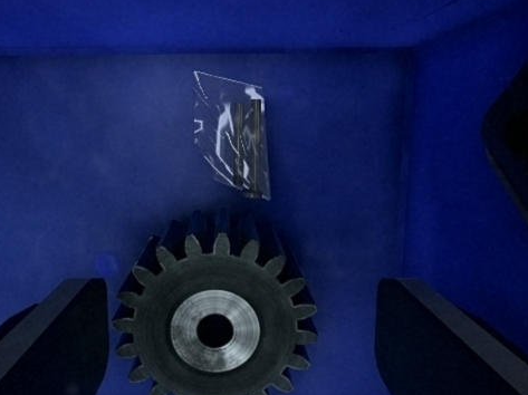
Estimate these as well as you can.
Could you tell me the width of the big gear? Roughly 2 in.
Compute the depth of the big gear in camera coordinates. Roughly 3 in.
